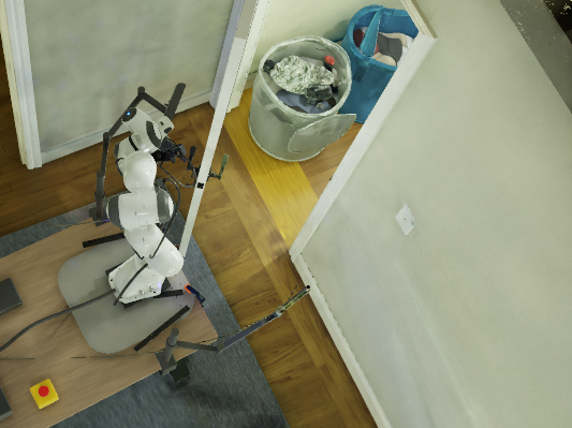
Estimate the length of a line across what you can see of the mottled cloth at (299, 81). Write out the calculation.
Physical size ≈ 15.8 cm
Edge pixels: (295, 93), (307, 62)
Size in the image = √((307 - 295)² + (93 - 62)²) = 33 px
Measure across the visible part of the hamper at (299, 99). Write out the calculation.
Physical size ≈ 63.6 cm
Edge pixels: (292, 38), (306, 159)
Size in the image = √((306 - 292)² + (159 - 38)²) = 122 px
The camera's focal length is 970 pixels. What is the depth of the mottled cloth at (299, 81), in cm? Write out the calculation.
Depth = focal length × physical size / size in the image = 970 × 15.8 / 33 = 464.4 cm
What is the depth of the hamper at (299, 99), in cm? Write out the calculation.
Depth = focal length × physical size / size in the image = 970 × 63.6 / 122 = 505.7 cm
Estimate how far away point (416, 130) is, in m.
3.140
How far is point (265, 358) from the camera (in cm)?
457.2
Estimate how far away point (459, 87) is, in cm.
281.0
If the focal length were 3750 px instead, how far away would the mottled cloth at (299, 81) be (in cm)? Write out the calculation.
Depth = focal length × physical size / size in the image = 3750 × 15.8 / 33 = 1795.5 cm
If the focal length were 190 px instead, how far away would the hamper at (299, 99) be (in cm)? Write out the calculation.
Depth = focal length × physical size / size in the image = 190 × 63.6 / 122 = 99.0 cm
